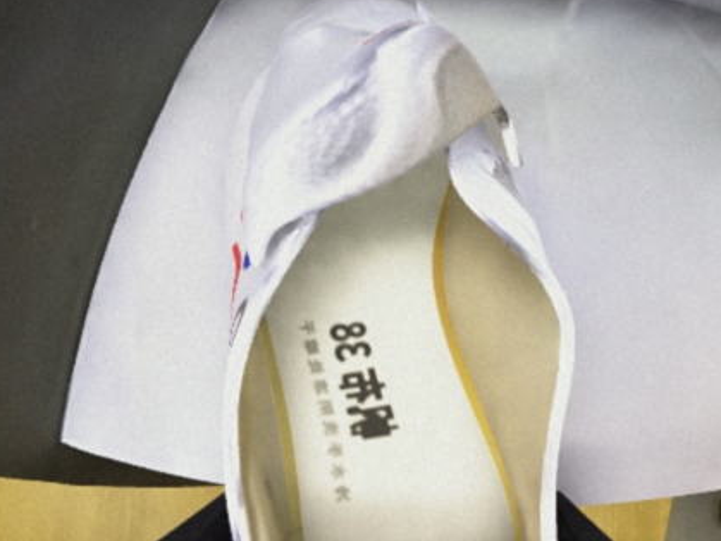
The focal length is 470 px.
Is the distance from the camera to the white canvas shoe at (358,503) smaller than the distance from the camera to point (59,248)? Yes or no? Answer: yes
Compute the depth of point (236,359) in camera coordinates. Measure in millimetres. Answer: about 86 mm
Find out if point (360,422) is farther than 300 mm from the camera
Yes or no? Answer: no
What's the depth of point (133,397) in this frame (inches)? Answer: about 6.4 in
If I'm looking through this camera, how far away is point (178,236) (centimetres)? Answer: about 18.9 cm
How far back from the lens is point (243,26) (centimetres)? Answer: about 24.5 cm
